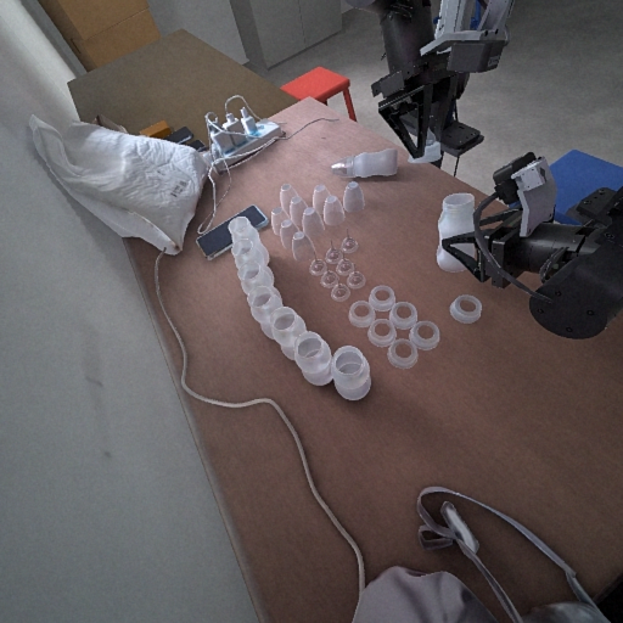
Depth of the white sack at pixel (128, 196) from the viewer in cm? Reply in plain English. Answer: Along the camera's viewing axis, the white sack at pixel (128, 196) is 58.7cm out.
Which is nearer to the camera, would you say: the bottle at pixel (375, 161) or the white collar ring at pixel (363, 320)? Reply in plain English. Answer: In the depth comparison of the bottle at pixel (375, 161) and the white collar ring at pixel (363, 320), the closer one is the white collar ring.
Is the surface at (449, 582) at a shallower depth than the surface at (253, 584)? Reply YES or NO. Answer: YES
Roughly how far is the white sack at pixel (128, 196) from the bottle at pixel (375, 161) in the actual scene in cm? Reply in plain English. Answer: A string stretched from the white sack at pixel (128, 196) to the bottle at pixel (375, 161) would measure 51.7cm.
